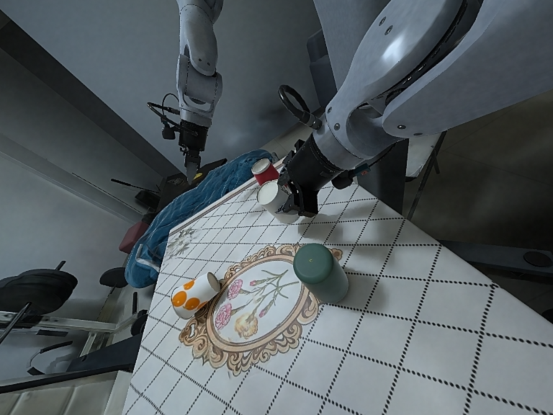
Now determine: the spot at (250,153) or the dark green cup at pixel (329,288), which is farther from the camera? Comparing how far the spot at (250,153) and the dark green cup at pixel (329,288) are from the camera, the farther is the spot at (250,153).
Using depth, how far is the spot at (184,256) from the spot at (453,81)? distance from the spot at (184,256) to the spot at (453,81) is roughly 683 millimetres
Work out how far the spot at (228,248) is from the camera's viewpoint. The camera sees the spot at (228,248) at a depth of 498 millimetres.
